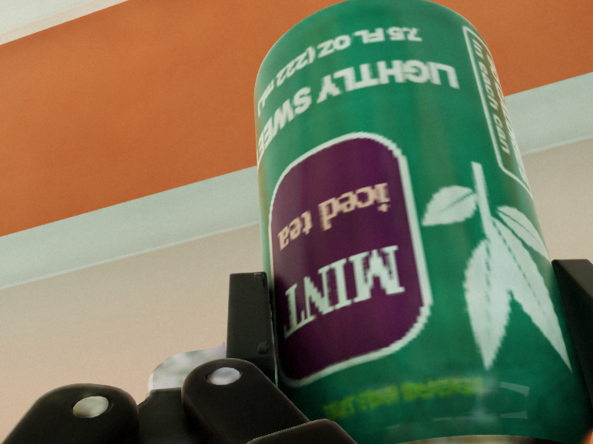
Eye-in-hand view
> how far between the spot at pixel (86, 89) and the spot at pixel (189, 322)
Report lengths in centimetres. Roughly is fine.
38cm
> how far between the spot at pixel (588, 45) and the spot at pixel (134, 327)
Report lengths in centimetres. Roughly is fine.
33cm
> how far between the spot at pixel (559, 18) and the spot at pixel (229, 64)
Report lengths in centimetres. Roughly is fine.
24cm
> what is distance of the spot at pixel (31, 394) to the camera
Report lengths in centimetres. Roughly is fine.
43cm
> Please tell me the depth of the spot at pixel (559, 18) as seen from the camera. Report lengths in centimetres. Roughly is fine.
55cm
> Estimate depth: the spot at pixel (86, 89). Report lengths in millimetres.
685mm
